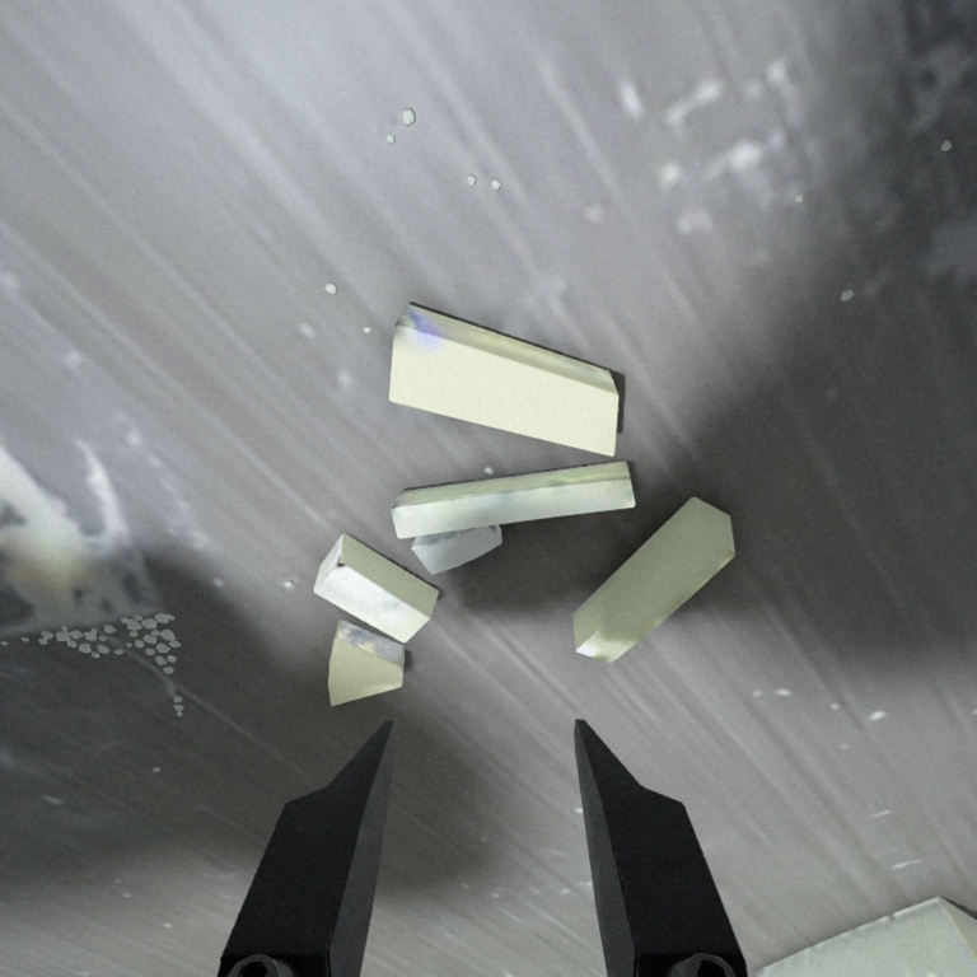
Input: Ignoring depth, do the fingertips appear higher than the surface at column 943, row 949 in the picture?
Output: yes
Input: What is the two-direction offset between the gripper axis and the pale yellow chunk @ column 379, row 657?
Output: left 2.9 cm, down 1.0 cm
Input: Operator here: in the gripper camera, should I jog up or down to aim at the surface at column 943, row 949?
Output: down
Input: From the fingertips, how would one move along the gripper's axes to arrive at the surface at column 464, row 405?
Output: left 0.4 cm, up 6.3 cm, forward 1.5 cm
